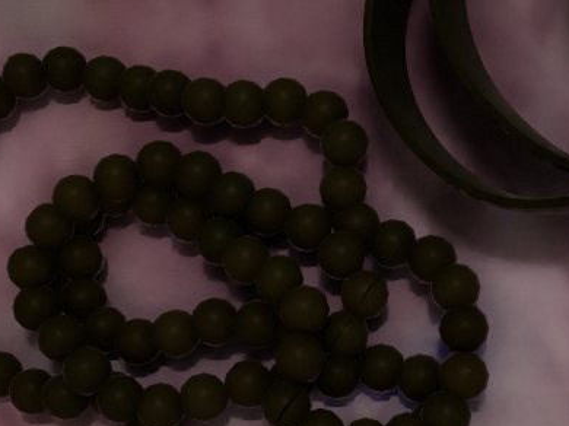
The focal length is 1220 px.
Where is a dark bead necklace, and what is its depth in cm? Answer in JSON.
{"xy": [458, 333], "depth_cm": 20.7}
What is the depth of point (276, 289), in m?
0.212
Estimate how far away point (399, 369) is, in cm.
21.4
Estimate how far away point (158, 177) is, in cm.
21.8
